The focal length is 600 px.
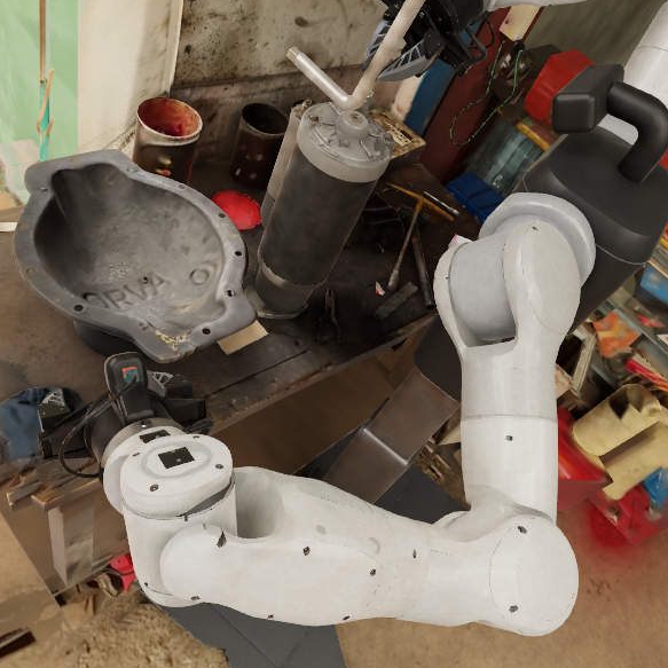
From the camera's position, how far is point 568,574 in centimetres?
53.5

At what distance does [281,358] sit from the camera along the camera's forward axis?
105.8 centimetres

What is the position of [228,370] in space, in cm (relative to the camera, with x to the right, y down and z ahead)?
(-17.6, 6.1, 100.7)

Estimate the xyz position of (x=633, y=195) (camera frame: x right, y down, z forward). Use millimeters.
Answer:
(332, -154, 682)

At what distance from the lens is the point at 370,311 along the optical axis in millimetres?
1196

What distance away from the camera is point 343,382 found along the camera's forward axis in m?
1.78

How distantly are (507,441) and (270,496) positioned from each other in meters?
0.24

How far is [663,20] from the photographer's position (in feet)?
2.76

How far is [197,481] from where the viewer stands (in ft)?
1.25

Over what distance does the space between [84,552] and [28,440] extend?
41.7cm

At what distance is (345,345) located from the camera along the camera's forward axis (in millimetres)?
1123

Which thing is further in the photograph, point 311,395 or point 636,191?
point 311,395

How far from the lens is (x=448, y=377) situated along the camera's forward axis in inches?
37.02

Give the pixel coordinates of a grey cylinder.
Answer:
(316, 197)

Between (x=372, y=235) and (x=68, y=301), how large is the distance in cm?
69.7

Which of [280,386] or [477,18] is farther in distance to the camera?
[280,386]

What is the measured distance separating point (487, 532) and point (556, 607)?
8.2 centimetres

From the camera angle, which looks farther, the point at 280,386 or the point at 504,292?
the point at 280,386
